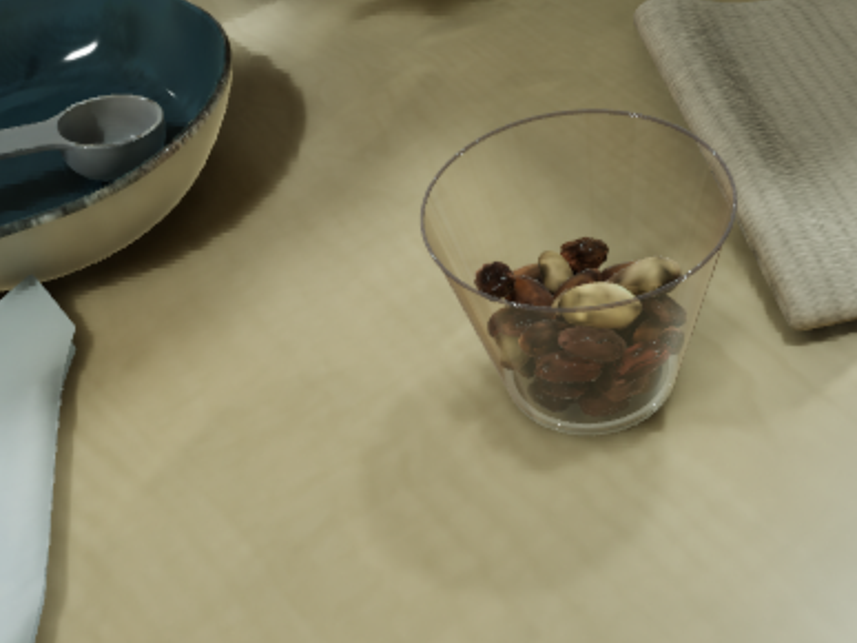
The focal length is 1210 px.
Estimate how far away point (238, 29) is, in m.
0.570
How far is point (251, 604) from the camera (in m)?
0.335
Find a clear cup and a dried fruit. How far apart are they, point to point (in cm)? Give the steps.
Clear cup: at (552, 375), depth ≈ 33.4 cm
Dried fruit: at (590, 253), depth ≈ 37.5 cm
Difference across the image ≈ 3.9 cm
Depth difference = 37.5 - 33.4 = 4.1 cm
Straight-line distance = √(difference across the image² + depth difference²) = √(3.9² + 4.1²) = 5.7 cm
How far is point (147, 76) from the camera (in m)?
0.532
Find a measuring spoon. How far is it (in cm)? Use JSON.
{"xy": [111, 134], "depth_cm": 49.6}
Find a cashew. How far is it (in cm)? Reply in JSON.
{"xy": [559, 271], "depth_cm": 37.2}
